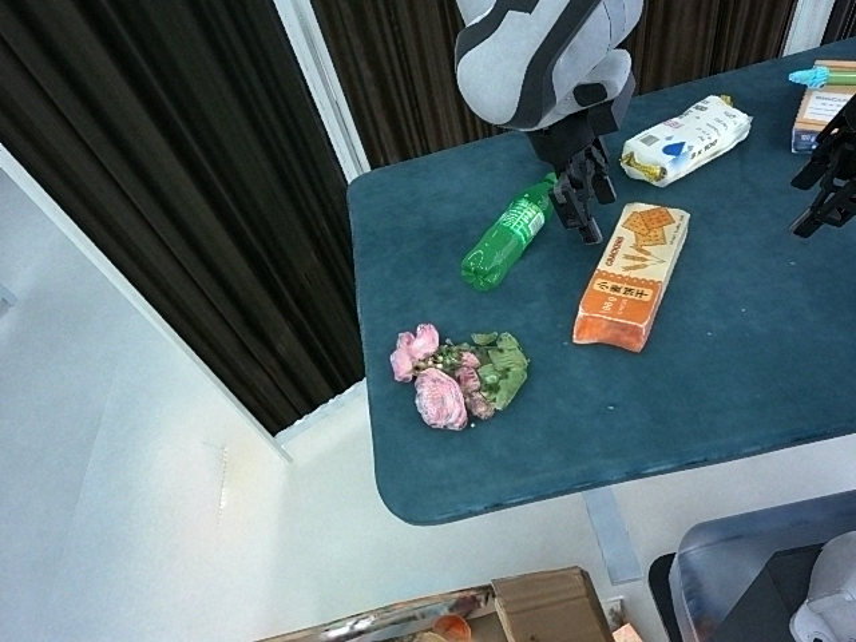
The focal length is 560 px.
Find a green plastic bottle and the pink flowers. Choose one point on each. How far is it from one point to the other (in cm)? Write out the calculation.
Green plastic bottle: pixel (484, 269), depth ≈ 79.2 cm
Pink flowers: pixel (450, 399), depth ≈ 66.2 cm
Difference in the image plane ≈ 17.3 cm
Depth difference = 79.2 − 66.2 = 13.0 cm
Straight-line distance = √(difference in the image plane² + depth difference²) = √(17.3² + 13.0²) = 21.6 cm
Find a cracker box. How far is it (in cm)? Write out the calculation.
Pixel: (619, 274)
Edge pixels: (598, 264), (664, 290)
Size in pixels = √((664 − 598)² + (290 − 264)²) = 71 px
Actual size ≈ 9.0 cm
Depth = focal length × actual size / size in pixels = 560 × 9.0 / 71 = 71.0 cm
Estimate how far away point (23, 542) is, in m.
1.624
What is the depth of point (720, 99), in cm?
91.4
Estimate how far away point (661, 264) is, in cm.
73.6
